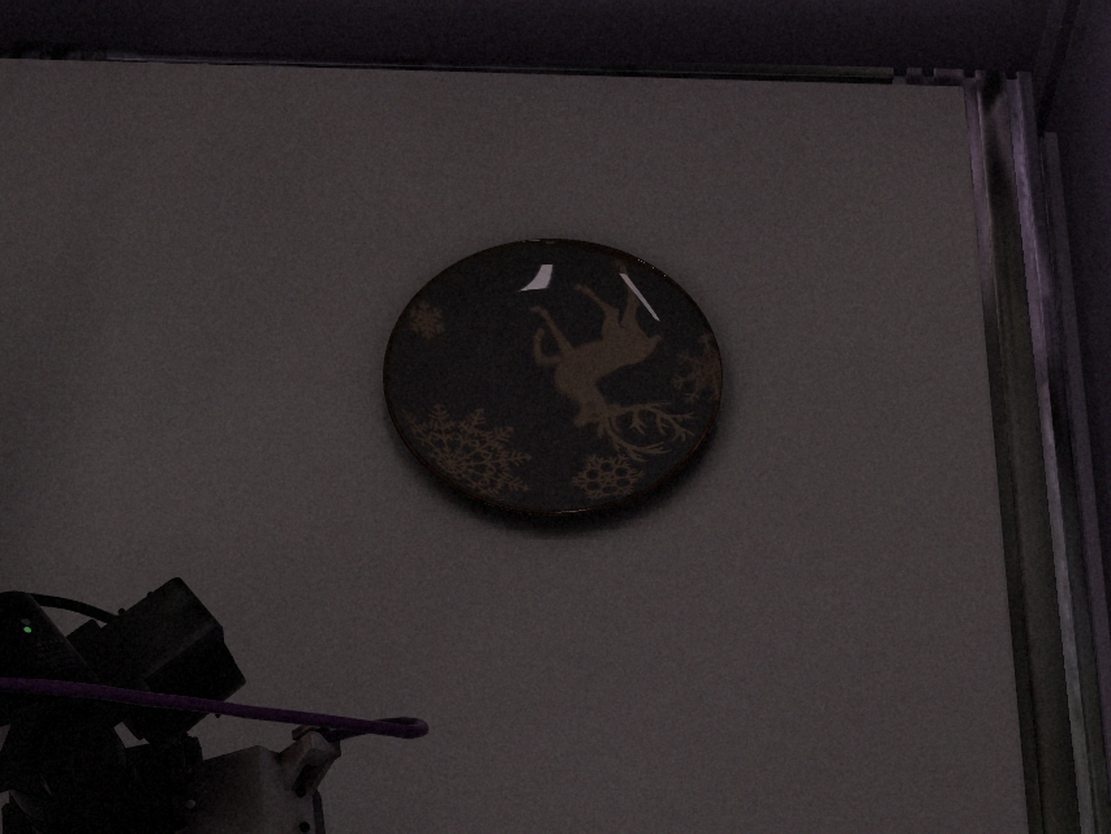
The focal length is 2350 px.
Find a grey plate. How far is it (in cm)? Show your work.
Position in the image: (595, 394)
Opposite edges: (383, 377), (722, 377)
Apparent span = 722 - 383 = 339 px
Real span ≈ 21.6 cm
Distance from the camera = focal length · real span / apparent span = 2350 · 21.6 / 339 = 149.7 cm
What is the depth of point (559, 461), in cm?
147.2
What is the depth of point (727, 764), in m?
1.363
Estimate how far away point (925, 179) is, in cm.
161.9
